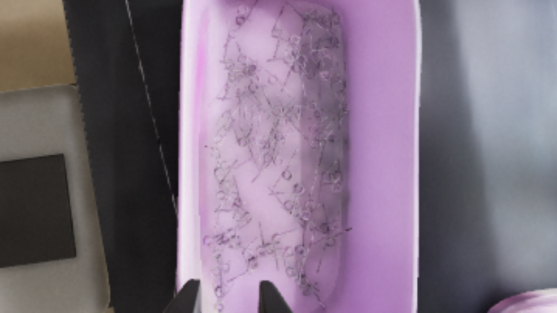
In gripper coordinates, the offset from the fingertips to the spot at pixel [247, 129] is 1cm to the right, 1cm up and 8cm forward.
